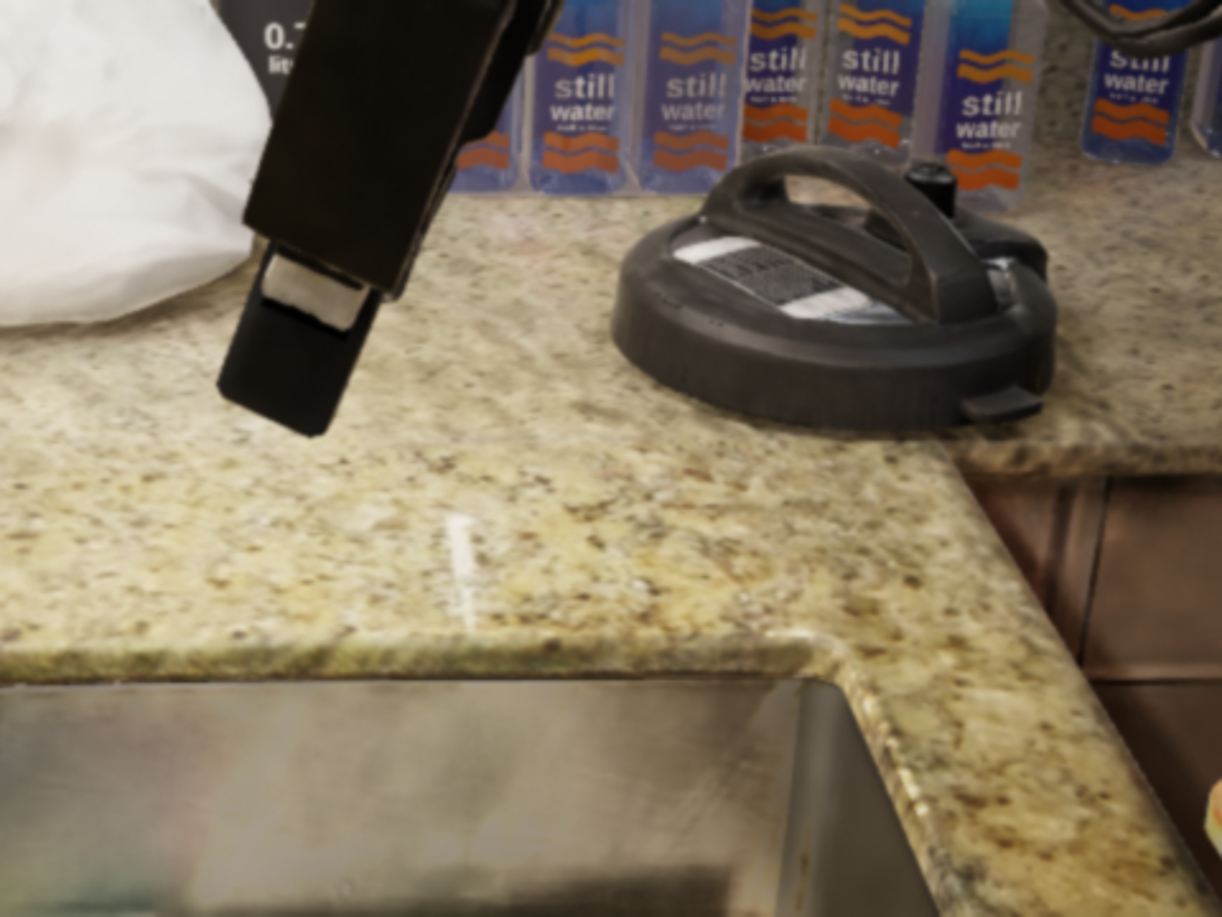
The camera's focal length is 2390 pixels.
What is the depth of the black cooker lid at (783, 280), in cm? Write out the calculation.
Physical span ≈ 21.6 cm
Edge pixels: (626, 250), (1056, 332)
Apparent span = √((1056 − 626)² + (332 − 250)²) = 438 px
Depth = focal length × physical span / apparent span = 2390 × 21.6 / 438 = 117.9 cm
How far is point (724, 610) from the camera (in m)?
0.976
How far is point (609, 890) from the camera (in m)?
1.004
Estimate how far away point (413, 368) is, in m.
1.194
